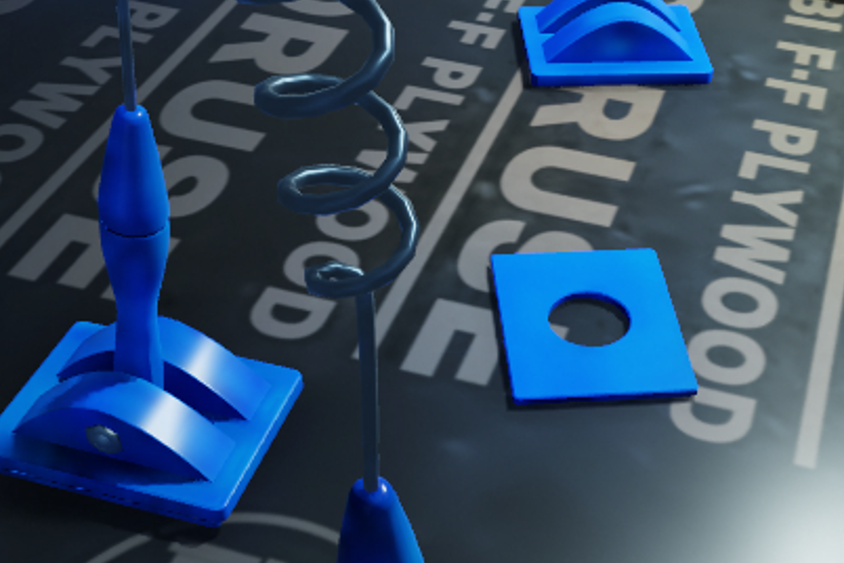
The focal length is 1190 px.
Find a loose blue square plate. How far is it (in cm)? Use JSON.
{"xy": [559, 274], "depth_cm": 23.7}
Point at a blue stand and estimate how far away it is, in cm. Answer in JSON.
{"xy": [116, 442], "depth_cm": 19.1}
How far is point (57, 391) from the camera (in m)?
0.20
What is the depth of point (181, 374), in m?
0.20
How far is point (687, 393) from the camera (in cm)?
21.6
